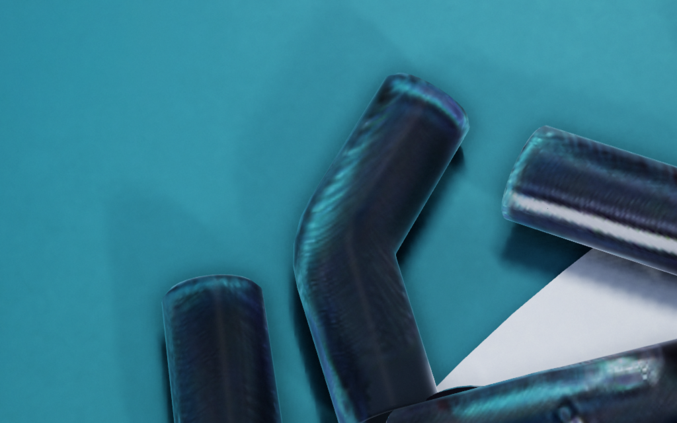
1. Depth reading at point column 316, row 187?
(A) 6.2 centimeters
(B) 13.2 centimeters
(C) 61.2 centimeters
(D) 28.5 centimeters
(C)
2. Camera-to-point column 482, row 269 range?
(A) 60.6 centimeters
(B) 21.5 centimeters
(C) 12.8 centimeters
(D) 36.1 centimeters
(A)
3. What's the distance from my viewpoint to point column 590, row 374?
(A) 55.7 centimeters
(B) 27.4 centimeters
(A)
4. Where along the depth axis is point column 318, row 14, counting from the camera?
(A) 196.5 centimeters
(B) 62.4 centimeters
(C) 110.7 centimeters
(B)
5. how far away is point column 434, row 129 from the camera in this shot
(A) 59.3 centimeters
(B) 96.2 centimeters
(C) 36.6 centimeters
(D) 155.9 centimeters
(A)
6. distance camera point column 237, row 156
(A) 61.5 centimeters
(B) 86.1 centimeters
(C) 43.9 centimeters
(A)
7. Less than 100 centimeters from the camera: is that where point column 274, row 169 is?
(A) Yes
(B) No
(A)
